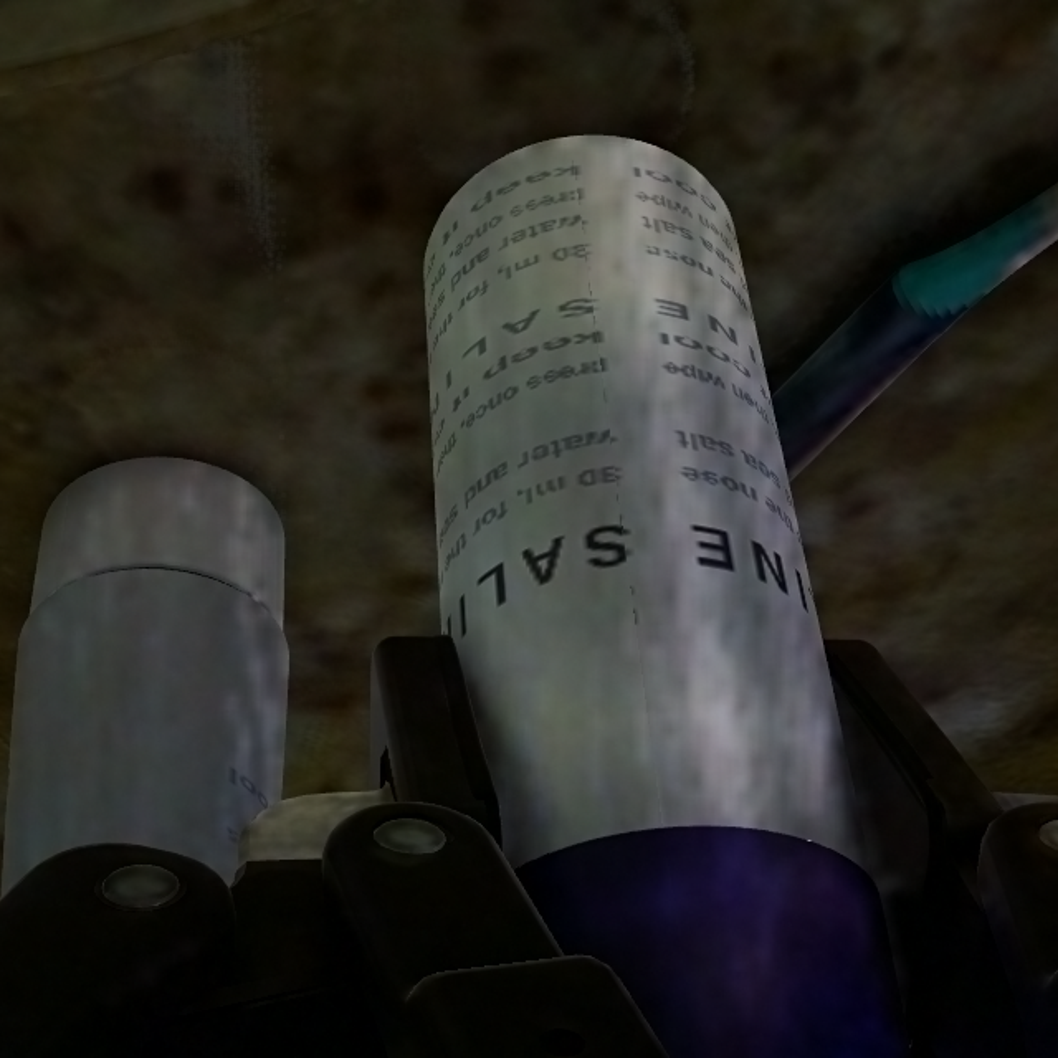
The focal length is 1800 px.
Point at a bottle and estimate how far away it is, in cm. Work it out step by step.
Pixel: (604, 362)
Edges: (438, 567), (789, 492)
Size in pixels = √((789 - 438)² + (567 - 492)²) = 359 px
Real size ≈ 3.3 cm
Depth = focal length · real size / size in pixels = 1800 · 3.3 / 359 = 16.5 cm
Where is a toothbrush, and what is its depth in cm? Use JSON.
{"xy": [974, 265], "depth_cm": 21.4}
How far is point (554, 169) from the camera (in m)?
0.185
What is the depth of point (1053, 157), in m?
0.212
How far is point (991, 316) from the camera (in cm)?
23.1
